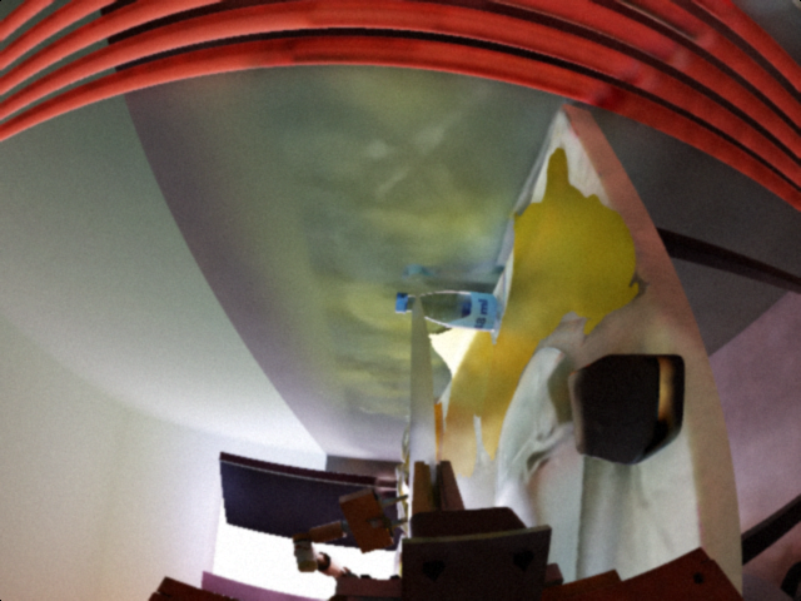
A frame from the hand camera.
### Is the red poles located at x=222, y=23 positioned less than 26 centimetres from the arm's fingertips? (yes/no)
no

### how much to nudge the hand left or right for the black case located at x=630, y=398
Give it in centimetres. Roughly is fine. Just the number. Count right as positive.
+11

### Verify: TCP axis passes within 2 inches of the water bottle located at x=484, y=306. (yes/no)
no

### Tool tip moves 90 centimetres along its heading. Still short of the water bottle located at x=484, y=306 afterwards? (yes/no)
no

